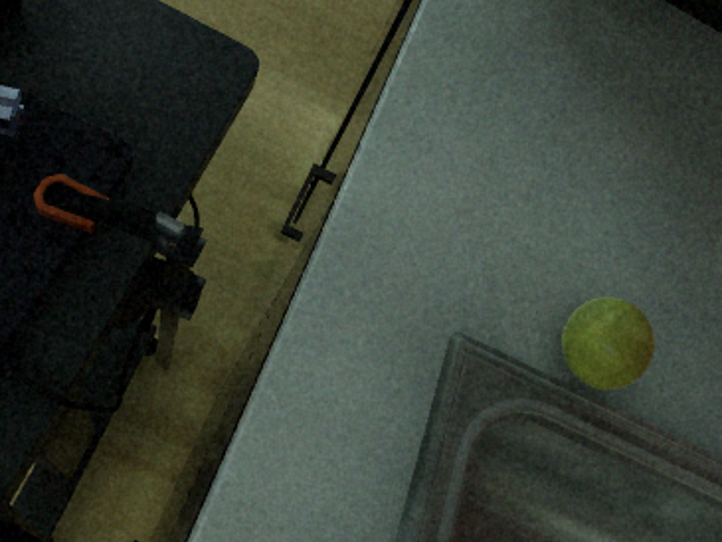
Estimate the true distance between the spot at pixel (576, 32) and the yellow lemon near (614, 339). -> Just about 0.372 m.
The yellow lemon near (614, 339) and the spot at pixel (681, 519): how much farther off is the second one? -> My estimate is 0.084 m.
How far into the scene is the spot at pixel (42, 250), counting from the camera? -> The camera is 0.332 m from the spot at pixel (42, 250).
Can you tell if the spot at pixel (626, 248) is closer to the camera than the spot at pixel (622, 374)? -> no
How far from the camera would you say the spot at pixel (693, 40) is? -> The spot at pixel (693, 40) sits about 0.689 m away.
